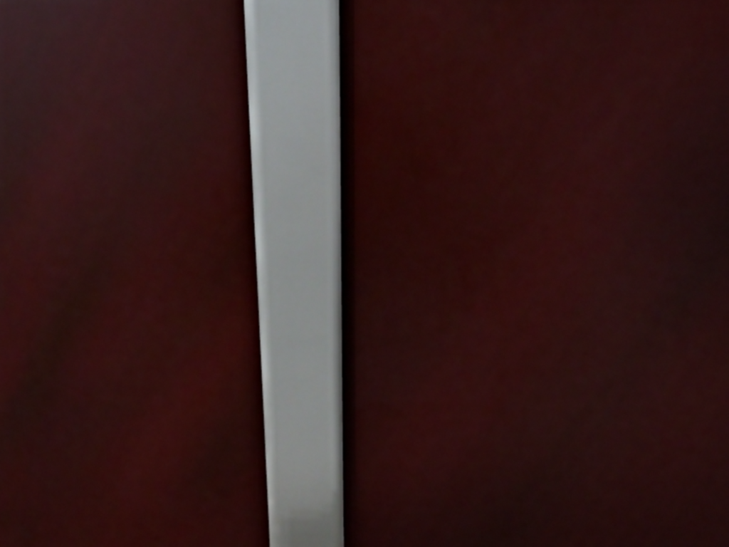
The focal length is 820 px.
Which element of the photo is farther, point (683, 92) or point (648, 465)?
point (648, 465)

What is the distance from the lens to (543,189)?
115mm

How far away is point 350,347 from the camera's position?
0.12 m

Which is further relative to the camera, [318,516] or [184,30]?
[318,516]

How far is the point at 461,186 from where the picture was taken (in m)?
0.12

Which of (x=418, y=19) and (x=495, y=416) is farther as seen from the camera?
(x=495, y=416)

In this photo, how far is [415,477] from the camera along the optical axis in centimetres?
13.1

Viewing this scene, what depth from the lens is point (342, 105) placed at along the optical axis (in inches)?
4.36

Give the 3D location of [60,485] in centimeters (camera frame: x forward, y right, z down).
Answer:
(13.0, -4.8, 3.3)

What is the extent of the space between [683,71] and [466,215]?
0.04 meters

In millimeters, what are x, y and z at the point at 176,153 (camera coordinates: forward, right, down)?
(112, -26, -16)

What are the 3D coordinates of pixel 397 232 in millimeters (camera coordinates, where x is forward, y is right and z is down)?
(117, 5, -6)

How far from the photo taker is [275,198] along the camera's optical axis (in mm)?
110

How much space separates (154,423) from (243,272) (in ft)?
0.09

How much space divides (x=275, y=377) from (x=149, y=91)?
0.142ft

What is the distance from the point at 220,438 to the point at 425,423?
0.03m

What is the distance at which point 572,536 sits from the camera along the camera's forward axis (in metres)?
0.14

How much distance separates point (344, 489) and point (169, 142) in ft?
0.20

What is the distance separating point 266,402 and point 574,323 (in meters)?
0.05

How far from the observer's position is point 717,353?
125 mm

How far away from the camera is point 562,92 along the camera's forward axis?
0.11 metres
